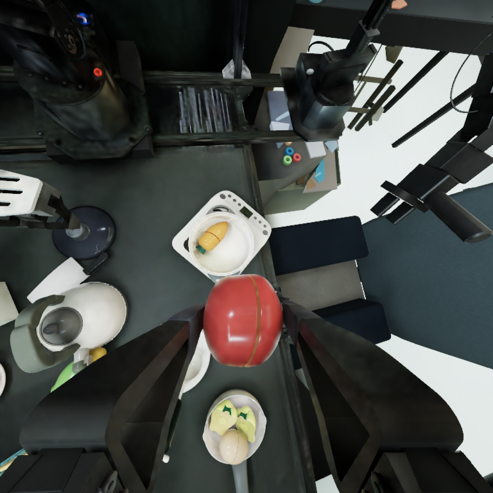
remaining TCP advance to the kettle lid? Roughly is fine. roughly 8cm
Relative move from jaws to the pepper at (x=248, y=427)? Roughly is fine. right 1cm, down 36cm, forward 6cm
Is the white toy kettle at (x=94, y=297) less than 14cm from where the fingers end? Return a boolean. false
